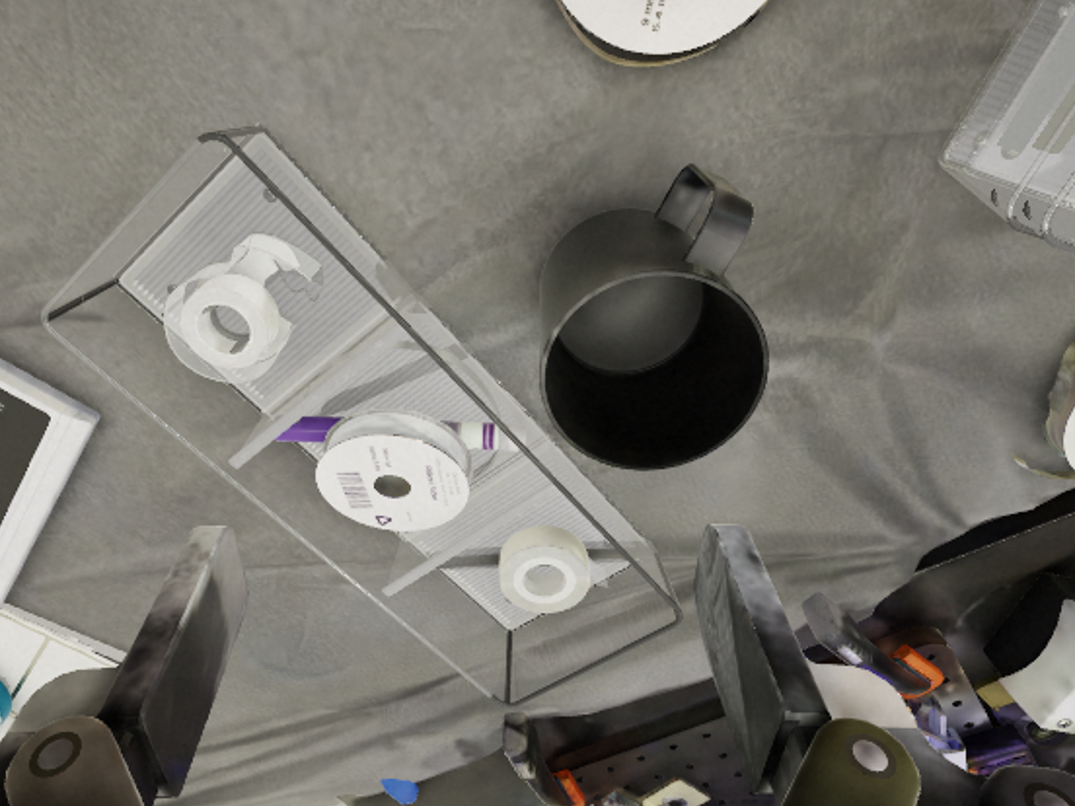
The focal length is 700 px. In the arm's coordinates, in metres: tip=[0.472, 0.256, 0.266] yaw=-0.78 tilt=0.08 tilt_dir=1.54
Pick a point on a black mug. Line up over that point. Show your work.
Black mug: pixel (674, 329)
Where the gripper would land: (500, 224)
Offset right in the image ~ 0.081 m
Offset up in the image ~ -0.039 m
Image right, in the arm's axes = (cos(yaw), sin(yaw)) = (cos(-0.78), sin(-0.78)) = (0.711, -0.703)
Image up, in the arm's axes = (-sin(yaw), cos(yaw)) = (0.703, 0.711)
Move = offset right * image right + offset up * image up = 0.081 * (0.711, -0.703) + (-0.039) * (0.703, 0.711) = (0.030, -0.085) m
New position = tip + move = (0.472, 0.256) + (0.030, -0.085) = (0.502, 0.171) m
Length of the move = sqrt(0.030**2 + (-0.085)**2) = 0.090 m
Lined up to begin with (within 0.02 m)? 0.090 >= 0.02, so no
